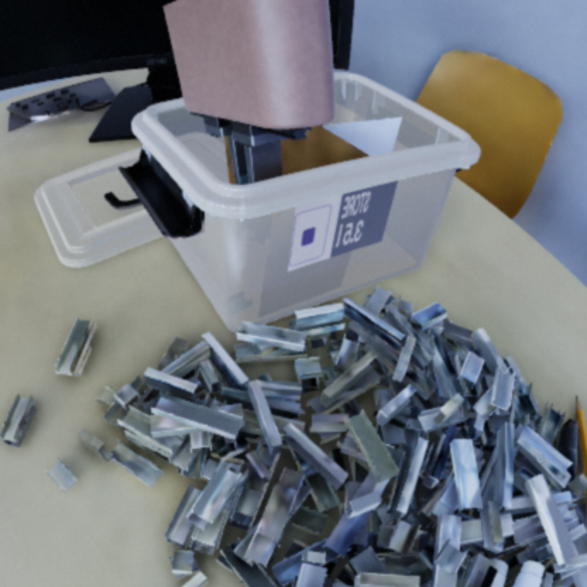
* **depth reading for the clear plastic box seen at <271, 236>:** 28.6 cm
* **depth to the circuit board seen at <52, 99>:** 69.6 cm
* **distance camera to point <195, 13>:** 23.4 cm
